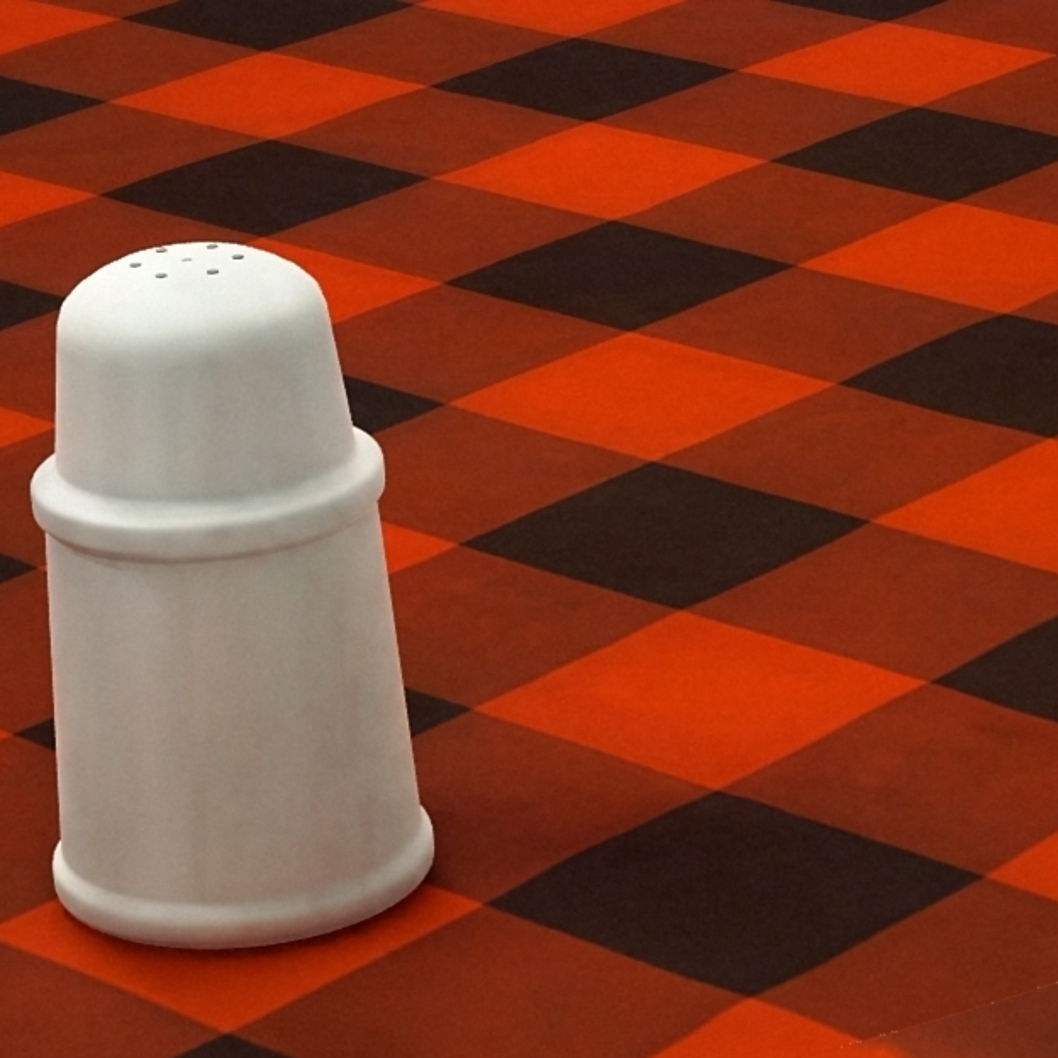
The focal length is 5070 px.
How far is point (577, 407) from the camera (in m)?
0.728
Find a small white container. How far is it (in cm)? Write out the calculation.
Location: (314, 819)
Edges: (162, 247), (255, 945)
Size in the image = √((255 - 162)² + (945 - 247)²) = 704 px
Physical size ≈ 7.7 cm
Distance = focal length · physical size / size in the image = 5070 · 7.7 / 704 = 55.5 cm
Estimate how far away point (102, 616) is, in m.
0.550
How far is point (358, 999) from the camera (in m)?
0.547
